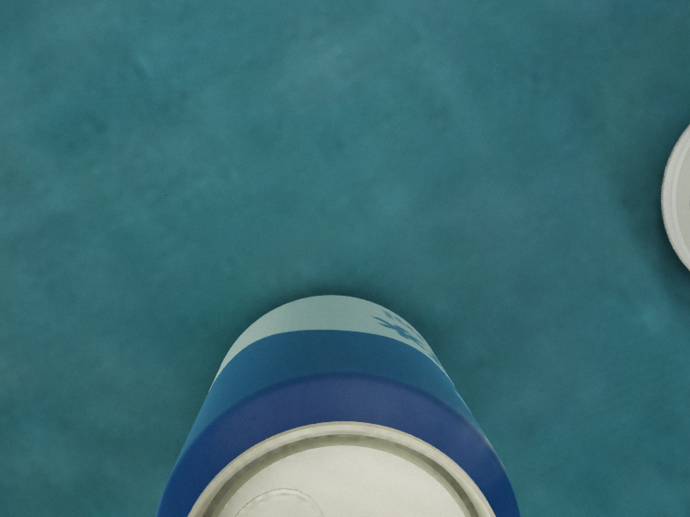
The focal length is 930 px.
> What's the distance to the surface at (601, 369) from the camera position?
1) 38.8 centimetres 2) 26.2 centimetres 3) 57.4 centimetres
2
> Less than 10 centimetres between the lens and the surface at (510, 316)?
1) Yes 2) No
2
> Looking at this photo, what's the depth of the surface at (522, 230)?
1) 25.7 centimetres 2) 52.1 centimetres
1
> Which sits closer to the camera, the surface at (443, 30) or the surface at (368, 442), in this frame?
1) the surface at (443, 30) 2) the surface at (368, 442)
2
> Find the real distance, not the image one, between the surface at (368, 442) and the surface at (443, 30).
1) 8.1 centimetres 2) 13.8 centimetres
2
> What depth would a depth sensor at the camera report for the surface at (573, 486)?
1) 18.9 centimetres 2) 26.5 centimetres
2
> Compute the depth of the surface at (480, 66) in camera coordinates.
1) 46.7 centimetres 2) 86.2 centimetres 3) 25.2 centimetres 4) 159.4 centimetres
3
